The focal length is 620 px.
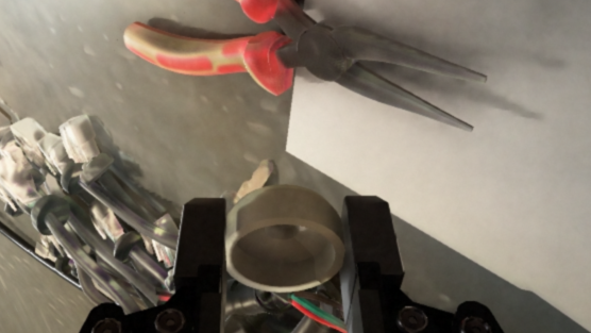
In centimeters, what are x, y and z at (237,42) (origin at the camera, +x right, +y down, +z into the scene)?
(-2.1, -4.6, 22.6)

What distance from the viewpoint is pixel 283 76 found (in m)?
0.221

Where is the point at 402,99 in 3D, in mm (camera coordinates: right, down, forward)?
(33, -21, 192)

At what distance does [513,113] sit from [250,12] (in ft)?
0.288

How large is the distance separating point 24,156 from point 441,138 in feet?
1.000

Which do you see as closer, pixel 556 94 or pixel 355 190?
pixel 556 94

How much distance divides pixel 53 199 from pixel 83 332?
310 mm

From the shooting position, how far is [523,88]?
0.180m

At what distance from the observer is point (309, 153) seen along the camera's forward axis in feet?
0.828

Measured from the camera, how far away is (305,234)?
128 millimetres

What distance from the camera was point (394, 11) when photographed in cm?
19.0

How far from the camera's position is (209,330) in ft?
0.324

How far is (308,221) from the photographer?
11.4cm

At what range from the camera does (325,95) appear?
228 mm

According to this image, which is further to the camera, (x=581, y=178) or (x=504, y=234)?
(x=504, y=234)

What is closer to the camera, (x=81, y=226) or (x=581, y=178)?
(x=581, y=178)

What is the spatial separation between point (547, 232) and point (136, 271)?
263mm

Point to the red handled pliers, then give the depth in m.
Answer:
(323, 56), 0.200 m
